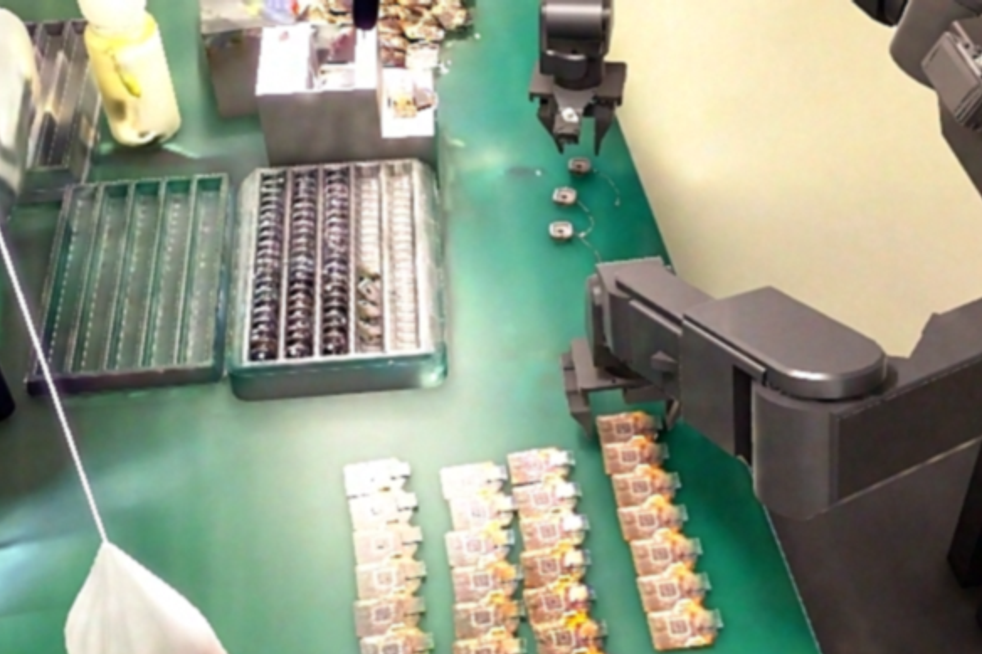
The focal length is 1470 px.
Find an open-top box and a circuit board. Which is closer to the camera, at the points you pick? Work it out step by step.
Open-top box: pixel (394, 118), depth: about 163.7 cm
Circuit board: pixel (611, 427), depth: about 141.9 cm
Comparison: 141.9 < 163.7
Closer to the camera: circuit board
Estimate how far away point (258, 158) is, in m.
1.726
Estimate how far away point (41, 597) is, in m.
1.305
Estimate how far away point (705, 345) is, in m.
1.058
